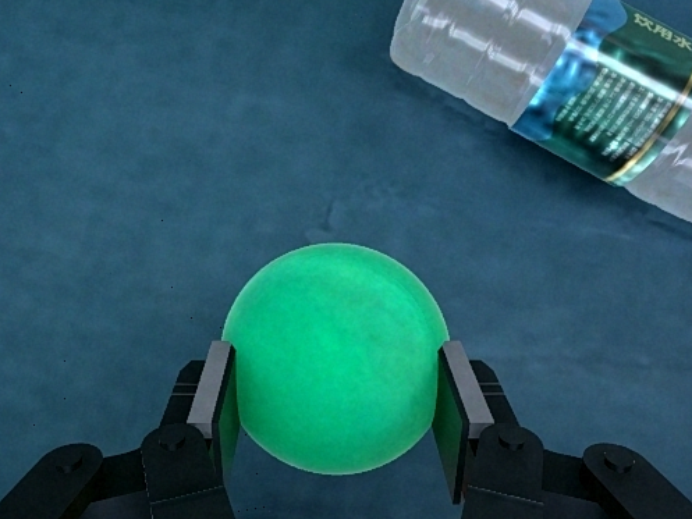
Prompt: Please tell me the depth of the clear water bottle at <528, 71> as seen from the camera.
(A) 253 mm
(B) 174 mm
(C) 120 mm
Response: A

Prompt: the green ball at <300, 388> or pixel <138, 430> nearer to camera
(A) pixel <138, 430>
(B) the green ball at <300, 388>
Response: B

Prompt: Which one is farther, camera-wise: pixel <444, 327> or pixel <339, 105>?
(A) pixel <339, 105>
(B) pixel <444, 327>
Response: A

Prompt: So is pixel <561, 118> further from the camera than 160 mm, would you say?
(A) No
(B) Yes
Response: B

